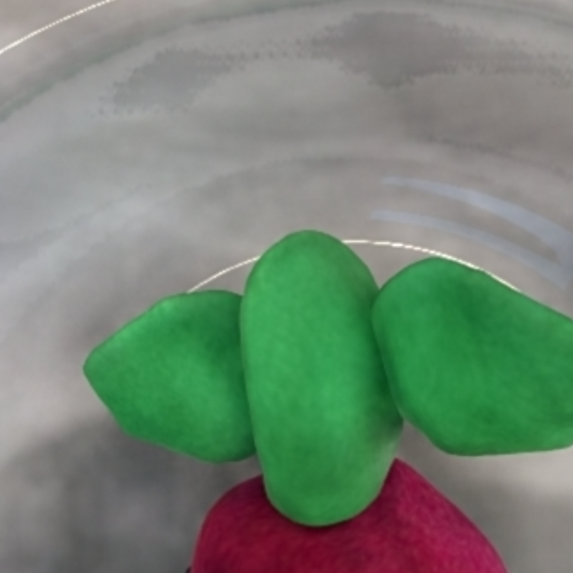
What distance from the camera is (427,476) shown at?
0.162m

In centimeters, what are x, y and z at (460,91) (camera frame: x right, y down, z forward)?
(2.7, -3.0, 11.8)

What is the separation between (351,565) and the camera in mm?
114

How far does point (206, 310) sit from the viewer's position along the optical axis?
124 mm

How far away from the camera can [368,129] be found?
0.434 feet

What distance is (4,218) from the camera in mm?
122

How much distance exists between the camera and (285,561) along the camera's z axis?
0.117 metres

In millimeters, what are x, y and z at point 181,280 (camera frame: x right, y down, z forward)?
(-21, -1, 156)

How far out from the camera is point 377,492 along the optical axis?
0.406ft

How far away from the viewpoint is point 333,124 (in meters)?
0.131

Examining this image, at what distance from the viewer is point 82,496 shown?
165 mm

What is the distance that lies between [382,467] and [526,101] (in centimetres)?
6.1

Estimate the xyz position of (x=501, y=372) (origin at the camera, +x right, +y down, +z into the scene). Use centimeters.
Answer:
(2.9, 1.2, 10.2)
